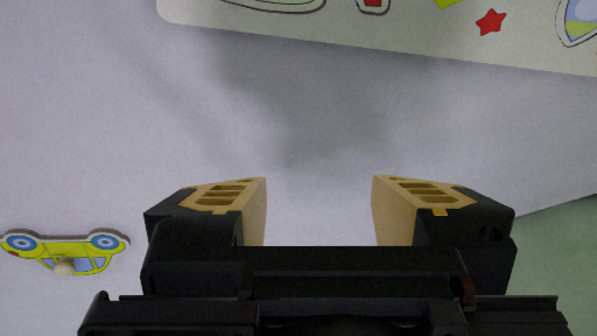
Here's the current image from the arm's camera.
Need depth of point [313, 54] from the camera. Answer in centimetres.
22.2 centimetres.
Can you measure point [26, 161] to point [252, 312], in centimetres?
20.8 centimetres.
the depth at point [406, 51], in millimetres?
217 millimetres.
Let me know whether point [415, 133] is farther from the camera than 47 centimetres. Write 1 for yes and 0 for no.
0
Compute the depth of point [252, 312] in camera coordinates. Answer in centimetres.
9.7 centimetres.
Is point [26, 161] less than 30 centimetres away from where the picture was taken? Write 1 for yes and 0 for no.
1
